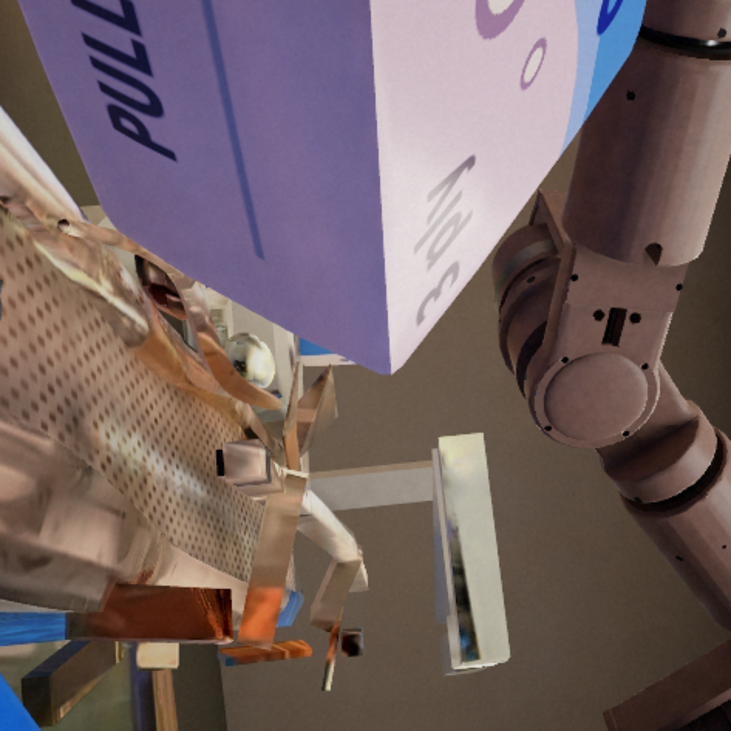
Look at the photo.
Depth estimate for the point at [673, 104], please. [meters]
0.470 m
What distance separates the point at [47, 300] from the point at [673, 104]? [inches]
12.0 in
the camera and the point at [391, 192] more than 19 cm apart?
No
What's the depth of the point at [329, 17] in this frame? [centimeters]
11.7 cm
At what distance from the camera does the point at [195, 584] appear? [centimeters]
85.7 cm
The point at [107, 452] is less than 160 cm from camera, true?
Yes
